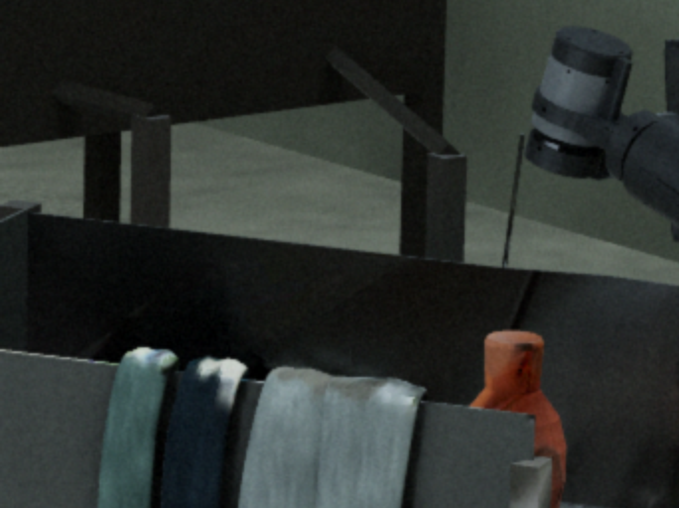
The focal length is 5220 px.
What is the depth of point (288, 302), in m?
4.59
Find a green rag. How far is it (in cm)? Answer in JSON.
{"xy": [124, 451], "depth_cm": 397.6}
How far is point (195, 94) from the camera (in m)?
5.33
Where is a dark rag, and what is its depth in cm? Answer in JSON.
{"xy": [211, 413], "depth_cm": 395.1}
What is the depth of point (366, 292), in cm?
456.9
